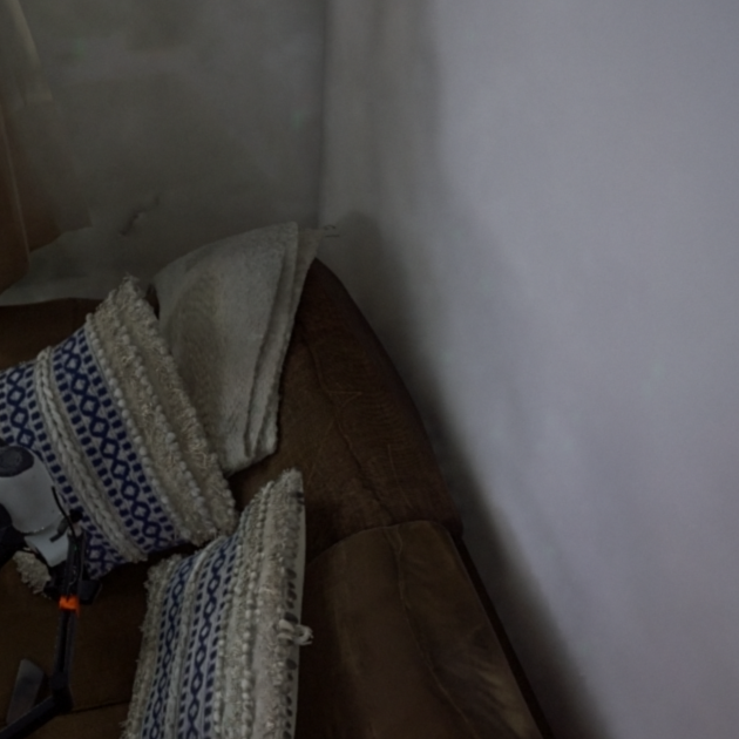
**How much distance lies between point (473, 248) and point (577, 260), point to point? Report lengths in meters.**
0.36

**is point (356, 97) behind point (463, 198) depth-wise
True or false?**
True.

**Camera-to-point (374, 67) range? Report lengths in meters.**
2.07

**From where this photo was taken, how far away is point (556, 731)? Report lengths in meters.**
1.82

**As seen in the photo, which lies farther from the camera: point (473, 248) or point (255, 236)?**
point (255, 236)

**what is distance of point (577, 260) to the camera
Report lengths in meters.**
1.43

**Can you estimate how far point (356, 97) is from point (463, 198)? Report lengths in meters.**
0.56

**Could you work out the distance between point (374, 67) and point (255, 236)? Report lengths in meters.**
0.40

